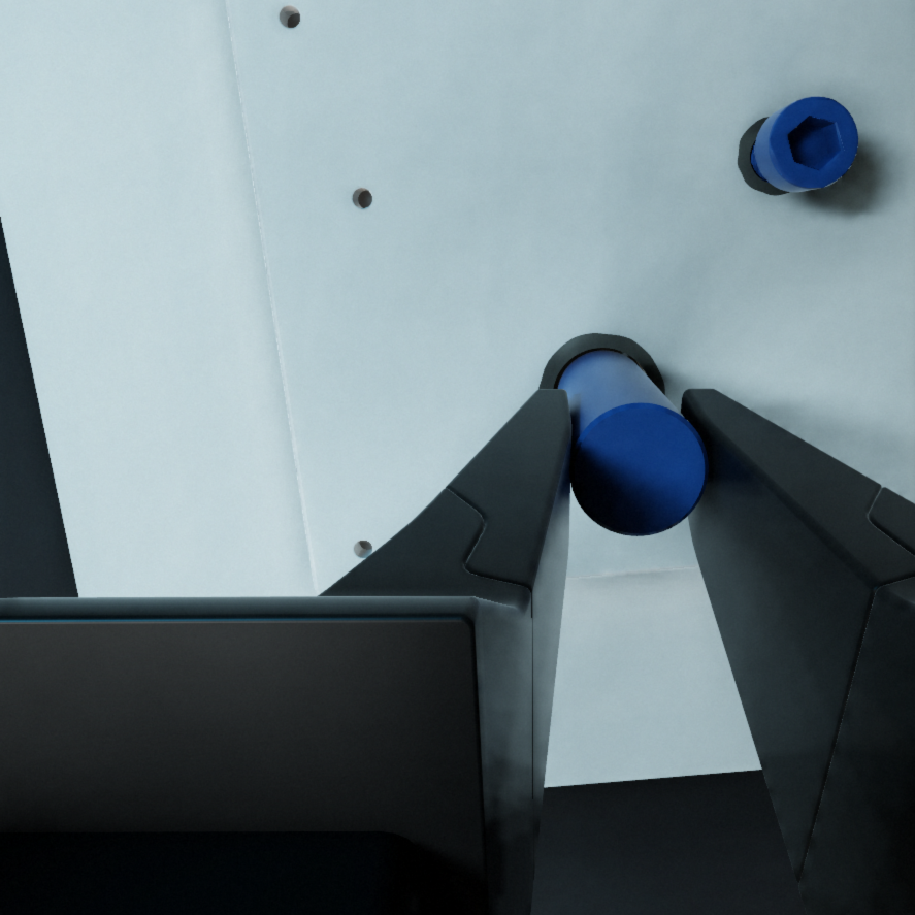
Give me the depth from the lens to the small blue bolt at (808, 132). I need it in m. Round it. 0.12 m
